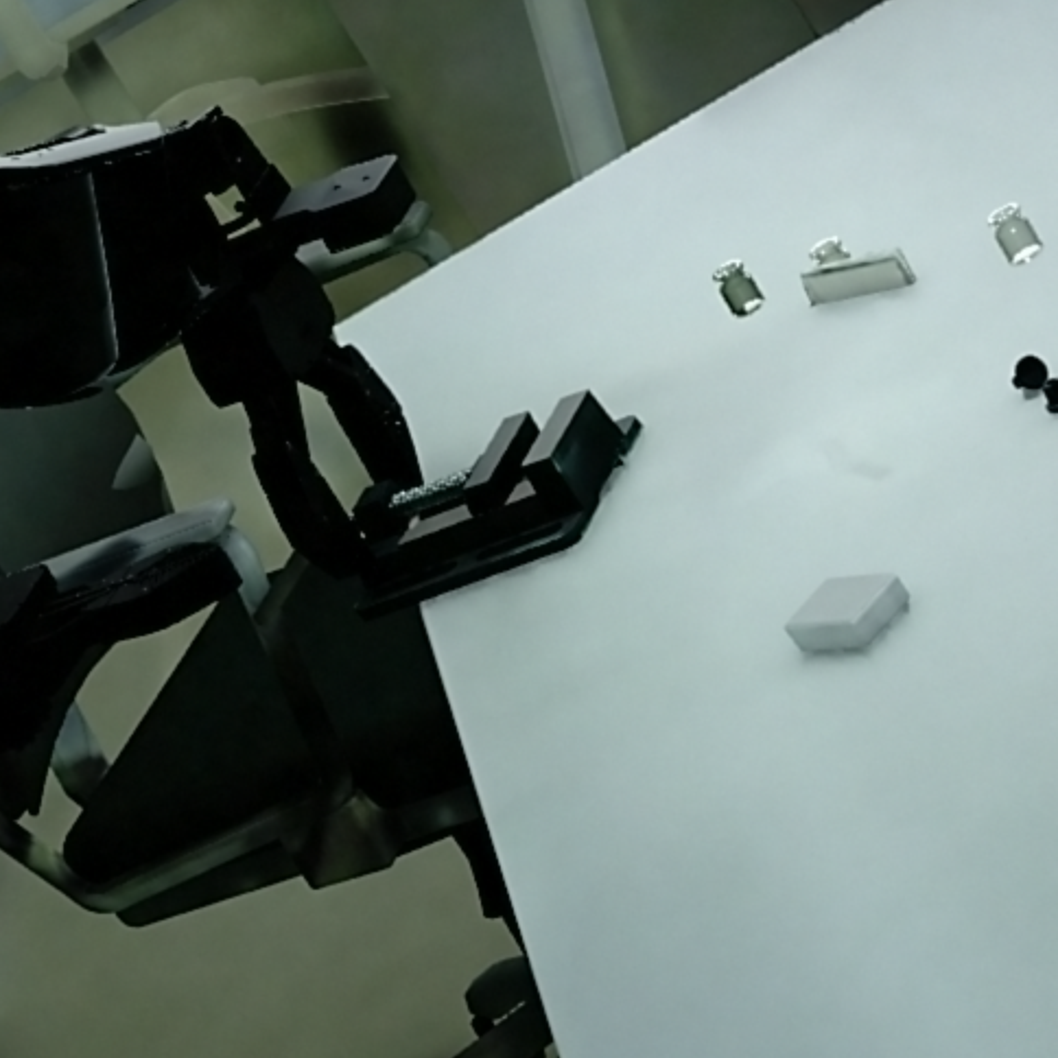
**Question:** Does the width of the white rectangular block exceed 0.12 m? Return a boolean.
**Answer:** False

**Question:** In three-dimensional space, how far apart are the white rectangular block at [838, 600] and the bench vise at [541, 482]? A rough figure will do.
**Answer:** ~0.4 m.

**Question:** Please report the distance between the lens and the bench vise. A rough figure will do.
**Answer:** ~3.7 m.

